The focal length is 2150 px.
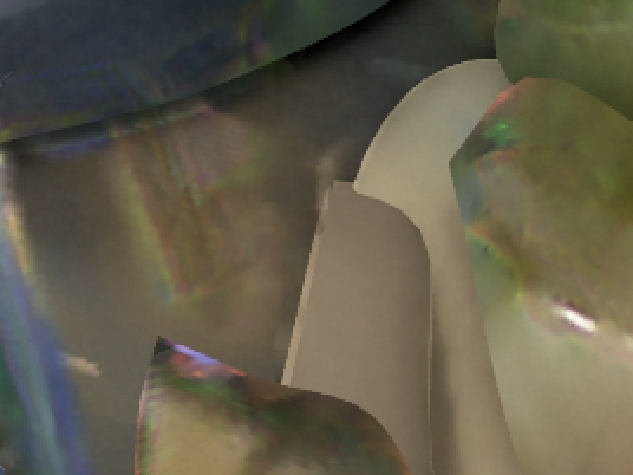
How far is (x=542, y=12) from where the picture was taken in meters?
0.44

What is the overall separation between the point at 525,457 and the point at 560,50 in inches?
4.49

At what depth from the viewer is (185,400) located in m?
0.28

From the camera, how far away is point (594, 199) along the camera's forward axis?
373 mm

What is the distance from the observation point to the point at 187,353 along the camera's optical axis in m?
0.29

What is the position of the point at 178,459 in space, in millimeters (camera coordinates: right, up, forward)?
(-18, -29, 278)

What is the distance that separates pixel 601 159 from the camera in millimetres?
383

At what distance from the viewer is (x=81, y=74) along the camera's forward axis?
0.42 m

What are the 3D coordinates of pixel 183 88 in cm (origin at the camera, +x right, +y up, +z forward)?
(-2.7, 3.0, 43.1)

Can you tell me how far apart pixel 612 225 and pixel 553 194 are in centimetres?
1.3

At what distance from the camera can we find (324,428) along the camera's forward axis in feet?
0.92

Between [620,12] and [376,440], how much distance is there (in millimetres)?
174

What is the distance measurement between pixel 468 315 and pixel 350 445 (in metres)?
0.11

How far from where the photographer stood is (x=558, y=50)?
431 mm

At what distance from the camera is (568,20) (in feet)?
1.42

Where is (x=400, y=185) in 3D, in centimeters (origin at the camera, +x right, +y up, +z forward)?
(1.6, 1.0, 41.9)

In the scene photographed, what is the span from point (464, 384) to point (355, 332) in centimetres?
2.3

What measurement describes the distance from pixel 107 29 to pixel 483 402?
11.4 cm
